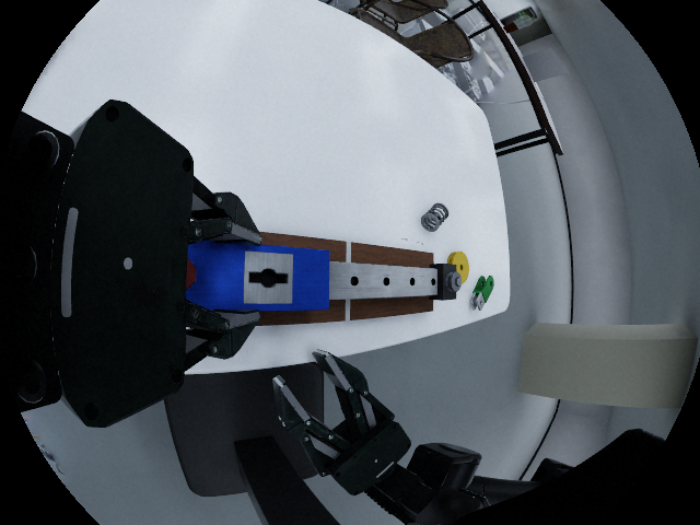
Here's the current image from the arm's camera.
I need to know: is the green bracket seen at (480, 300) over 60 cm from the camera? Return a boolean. False
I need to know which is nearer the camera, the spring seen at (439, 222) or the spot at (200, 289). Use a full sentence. In the comparison between the spring seen at (439, 222) and the spot at (200, 289), the closer to the camera is the spot at (200, 289).
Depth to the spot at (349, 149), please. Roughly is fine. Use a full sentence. Seen from the camera, the spot at (349, 149) lies at a depth of 29 cm.
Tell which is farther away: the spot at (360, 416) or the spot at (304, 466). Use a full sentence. Between the spot at (360, 416) and the spot at (304, 466), the one lying at greater depth is the spot at (304, 466).
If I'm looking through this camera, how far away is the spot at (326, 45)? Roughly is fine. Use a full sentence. The spot at (326, 45) has a depth from the camera of 28 cm.
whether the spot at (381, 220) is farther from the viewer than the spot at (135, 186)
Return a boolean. True
